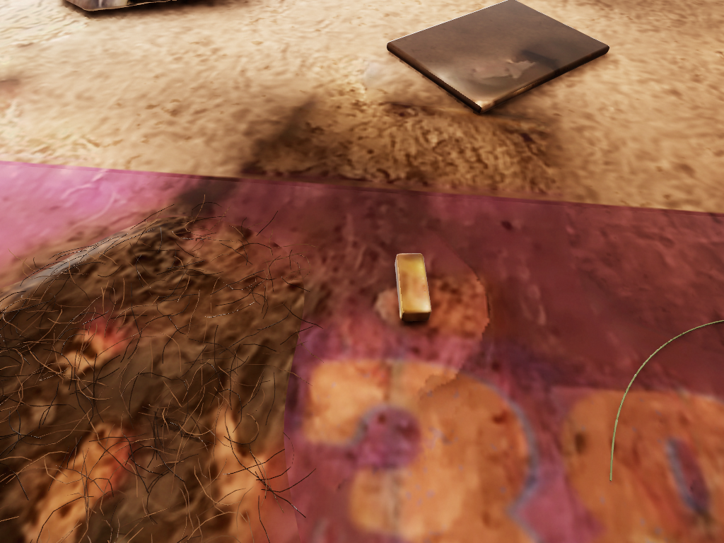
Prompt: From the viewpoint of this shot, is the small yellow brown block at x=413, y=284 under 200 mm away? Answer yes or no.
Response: no

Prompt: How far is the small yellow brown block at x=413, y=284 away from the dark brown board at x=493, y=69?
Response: About 326 mm.

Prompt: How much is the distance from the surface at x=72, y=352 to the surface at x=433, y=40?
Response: Around 509 mm.

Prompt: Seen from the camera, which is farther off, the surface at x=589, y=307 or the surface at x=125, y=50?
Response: I think the surface at x=125, y=50.

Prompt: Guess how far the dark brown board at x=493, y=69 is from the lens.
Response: Depth: 467 mm.

